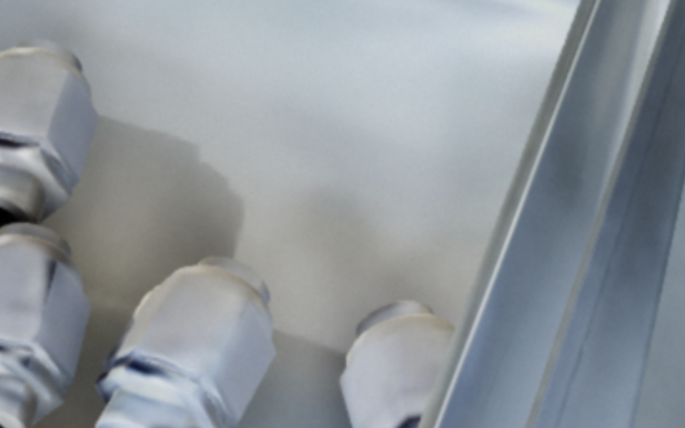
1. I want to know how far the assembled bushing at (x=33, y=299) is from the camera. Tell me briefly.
Approximately 14.0 in.
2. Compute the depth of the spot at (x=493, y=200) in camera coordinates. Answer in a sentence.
It's roughly 16.4 in from the lens.
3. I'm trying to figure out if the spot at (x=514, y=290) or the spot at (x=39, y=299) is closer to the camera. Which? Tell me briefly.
The spot at (x=514, y=290), I think.
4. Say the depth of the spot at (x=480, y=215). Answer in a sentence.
That's 16.3 in.
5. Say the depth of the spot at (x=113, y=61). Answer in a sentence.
I'd say 16.8 in.
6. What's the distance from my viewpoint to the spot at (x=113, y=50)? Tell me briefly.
Depth: 16.9 in.
